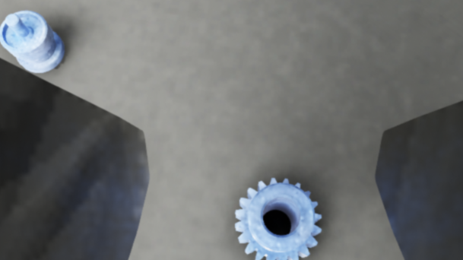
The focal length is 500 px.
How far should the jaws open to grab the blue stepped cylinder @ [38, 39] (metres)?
0.013 metres.
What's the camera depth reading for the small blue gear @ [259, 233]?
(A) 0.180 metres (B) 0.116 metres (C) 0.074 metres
(B) 0.116 metres
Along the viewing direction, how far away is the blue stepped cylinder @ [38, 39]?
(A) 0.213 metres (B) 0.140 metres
(B) 0.140 metres
